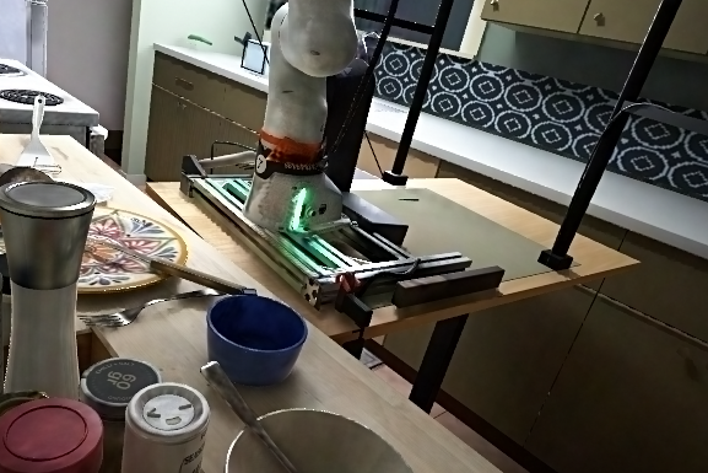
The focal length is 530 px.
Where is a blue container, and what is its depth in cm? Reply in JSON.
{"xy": [258, 344], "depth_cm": 59.8}
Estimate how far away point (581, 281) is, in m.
1.209
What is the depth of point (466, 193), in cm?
166.5
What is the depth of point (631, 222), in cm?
150.3
